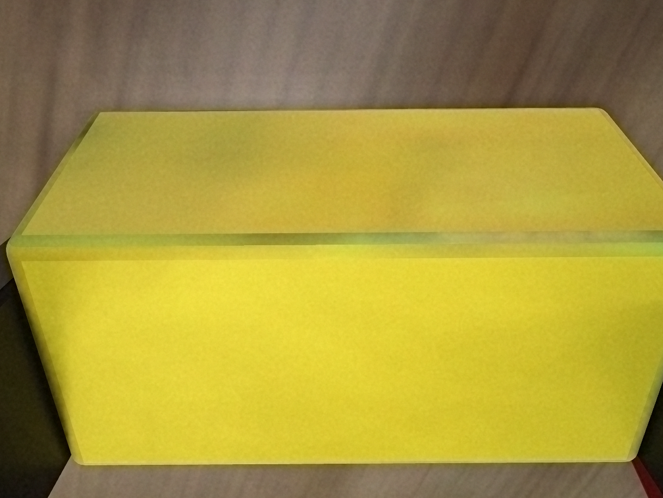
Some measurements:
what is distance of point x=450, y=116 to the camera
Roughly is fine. I'd estimate 8 cm.
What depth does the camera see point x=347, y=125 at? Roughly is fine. Approximately 8 cm.
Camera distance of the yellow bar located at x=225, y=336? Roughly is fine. It's roughly 7 cm from the lens.
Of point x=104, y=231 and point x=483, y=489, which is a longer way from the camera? Looks like point x=483, y=489.
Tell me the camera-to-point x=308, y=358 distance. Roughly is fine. 7 cm, roughly.
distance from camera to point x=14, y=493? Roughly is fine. Point x=14, y=493 sits about 6 cm away.
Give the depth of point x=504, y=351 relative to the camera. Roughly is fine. 7 cm or so.
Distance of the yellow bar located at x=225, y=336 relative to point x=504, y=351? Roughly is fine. Estimated: 3 cm.
